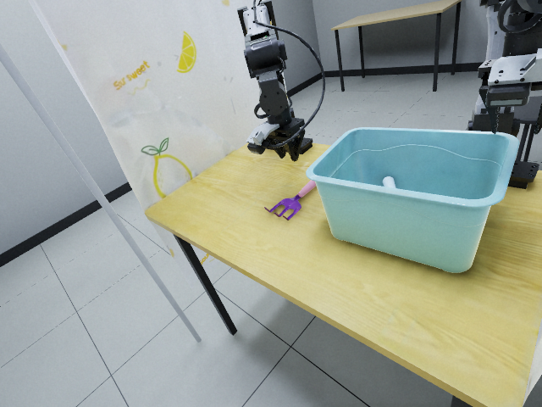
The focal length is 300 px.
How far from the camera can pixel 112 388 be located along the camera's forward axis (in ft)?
4.365

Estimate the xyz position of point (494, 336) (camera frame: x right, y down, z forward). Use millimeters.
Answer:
(326, 194, 438)

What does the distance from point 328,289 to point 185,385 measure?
1.022 m

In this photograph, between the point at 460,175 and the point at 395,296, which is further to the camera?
the point at 460,175

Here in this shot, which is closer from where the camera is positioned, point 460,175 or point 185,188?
point 460,175

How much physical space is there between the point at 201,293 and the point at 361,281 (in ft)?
4.160

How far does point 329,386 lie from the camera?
3.677 ft

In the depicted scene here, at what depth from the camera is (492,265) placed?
0.530 m

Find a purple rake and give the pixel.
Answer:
(312, 185)

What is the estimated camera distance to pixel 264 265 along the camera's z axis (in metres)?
0.668

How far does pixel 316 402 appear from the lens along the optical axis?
1089 mm

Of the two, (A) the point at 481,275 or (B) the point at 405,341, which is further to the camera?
(A) the point at 481,275

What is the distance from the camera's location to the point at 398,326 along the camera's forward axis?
0.485 m

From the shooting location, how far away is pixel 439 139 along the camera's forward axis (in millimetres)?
608

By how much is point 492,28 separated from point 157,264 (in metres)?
1.951

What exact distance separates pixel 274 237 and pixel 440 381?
425 mm

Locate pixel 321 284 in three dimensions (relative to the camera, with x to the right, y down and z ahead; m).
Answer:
(0.099, 0.159, 0.589)

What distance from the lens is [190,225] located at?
876 mm

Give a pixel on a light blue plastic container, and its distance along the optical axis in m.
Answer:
(444, 197), 0.444 m
